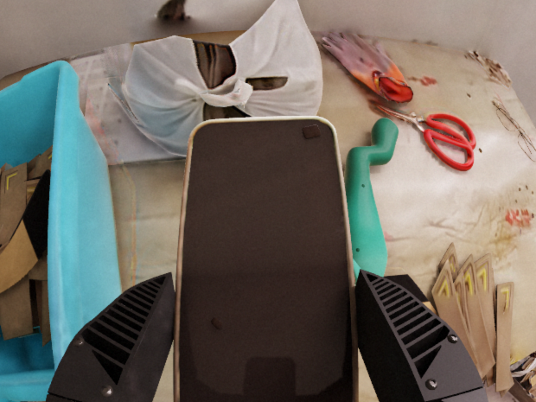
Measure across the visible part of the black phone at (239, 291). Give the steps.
Real size: about 7.5 cm
Opposite edges: (174, 291), (355, 291)
Apparent size = 355 - 174 = 181 px
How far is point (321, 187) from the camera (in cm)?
13.9
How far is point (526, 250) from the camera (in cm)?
34.5
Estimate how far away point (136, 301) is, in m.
0.10
